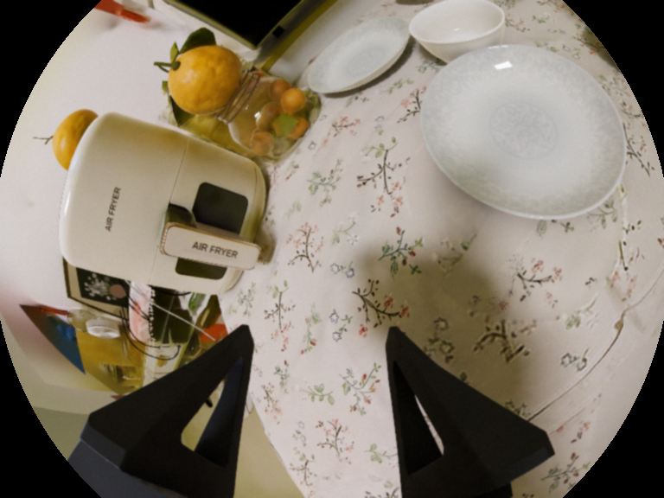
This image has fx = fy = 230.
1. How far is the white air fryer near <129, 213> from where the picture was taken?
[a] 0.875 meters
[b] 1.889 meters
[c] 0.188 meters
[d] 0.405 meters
[c]
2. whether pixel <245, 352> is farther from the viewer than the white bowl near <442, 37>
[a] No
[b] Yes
[a]
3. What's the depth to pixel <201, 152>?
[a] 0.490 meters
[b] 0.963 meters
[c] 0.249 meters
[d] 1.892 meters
[c]
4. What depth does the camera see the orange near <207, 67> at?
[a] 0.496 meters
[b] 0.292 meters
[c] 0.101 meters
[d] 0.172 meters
[d]
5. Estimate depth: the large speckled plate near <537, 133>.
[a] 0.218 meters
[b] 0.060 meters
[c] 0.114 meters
[c]
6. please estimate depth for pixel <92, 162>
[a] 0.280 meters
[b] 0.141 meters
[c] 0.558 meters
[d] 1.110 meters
[b]
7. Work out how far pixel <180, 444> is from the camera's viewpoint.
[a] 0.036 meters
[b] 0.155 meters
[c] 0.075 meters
[a]
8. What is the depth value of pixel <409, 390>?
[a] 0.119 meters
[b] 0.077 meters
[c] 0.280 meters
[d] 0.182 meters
[b]
